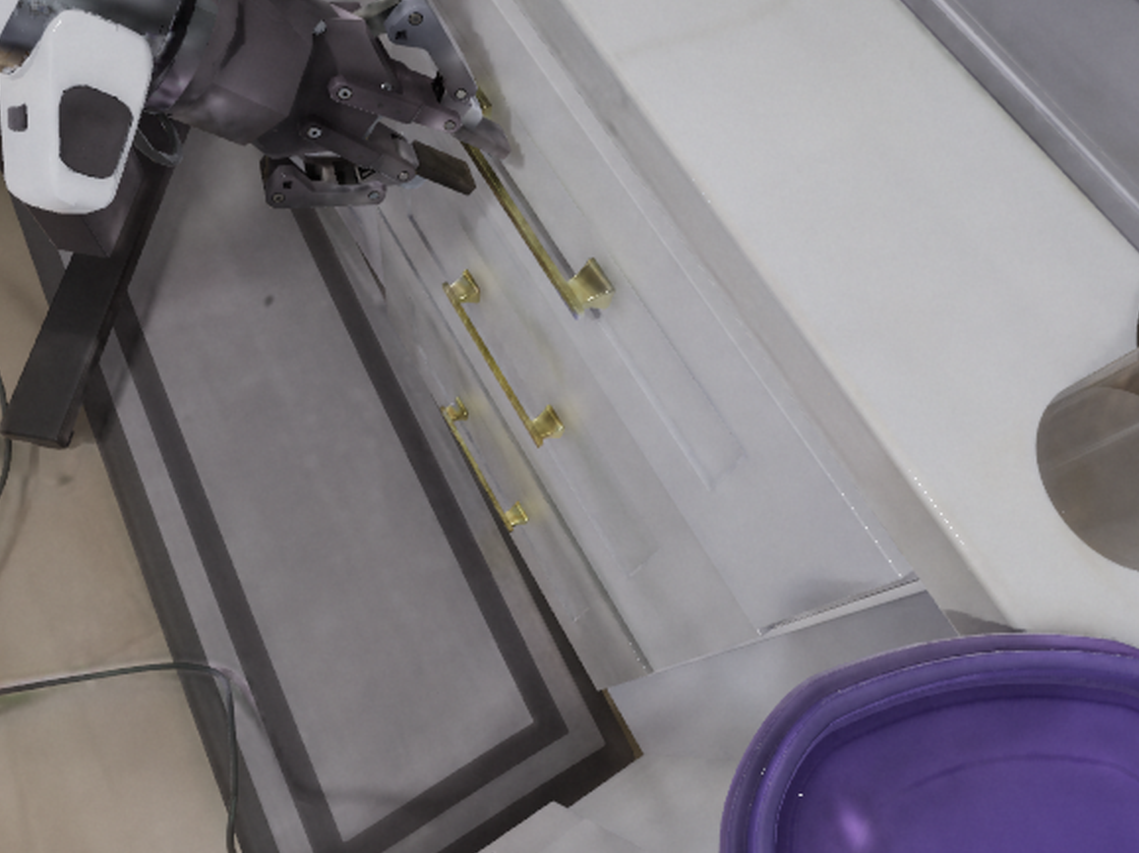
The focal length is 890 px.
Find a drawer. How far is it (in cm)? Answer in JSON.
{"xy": [461, 384], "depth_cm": 91.7}
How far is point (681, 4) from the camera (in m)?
0.364
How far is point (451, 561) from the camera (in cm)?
114.9
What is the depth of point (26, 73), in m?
0.318
